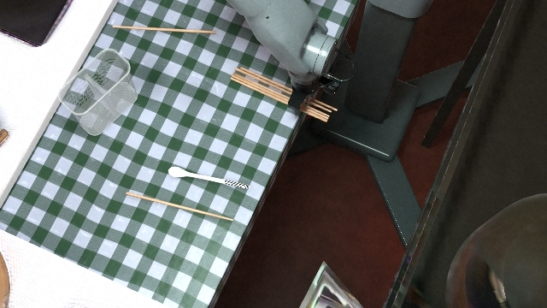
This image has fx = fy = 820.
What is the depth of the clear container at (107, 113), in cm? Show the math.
Physical span ≈ 16.0 cm
Opposite edges: (74, 116), (129, 65)
Span in the image = sqrt((129 - 74)^2 + (116 - 65)^2) = 75 px
Depth = focal length * physical span / span in the image = 820 * 16.0 / 75 = 174.9 cm
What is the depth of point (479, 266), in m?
1.107
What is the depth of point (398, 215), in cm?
239.8
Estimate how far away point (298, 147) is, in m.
2.462
